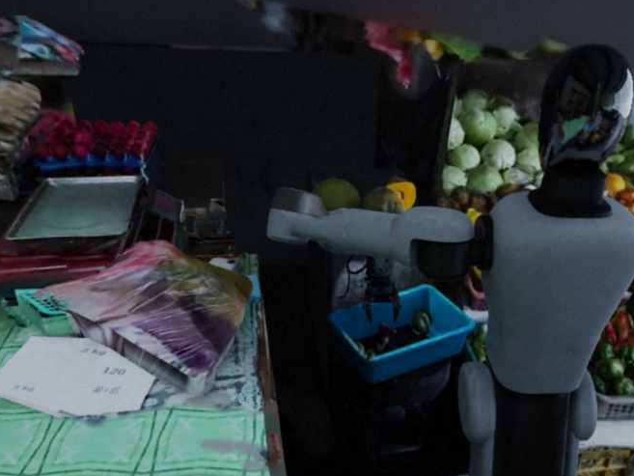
Range to pixel 433,349?
A) 2.99 m B) 5.52 m C) 1.62 m
C)
If I'm looking through this camera, how far away is the scale pan at 59,215?
A) 1.39 m B) 1.96 m C) 0.99 m
A)
Tell me which of pixel 579,365 and pixel 393,466 sits nearer to the lens.
A) pixel 393,466 B) pixel 579,365
B)
Which one is less deep in the scene, pixel 72,387 or pixel 599,472?
A) pixel 72,387 B) pixel 599,472
A)
Please estimate how far the scale pan at 59,215 lies from pixel 72,387.
A) 0.77 m B) 1.40 m C) 0.42 m
C)
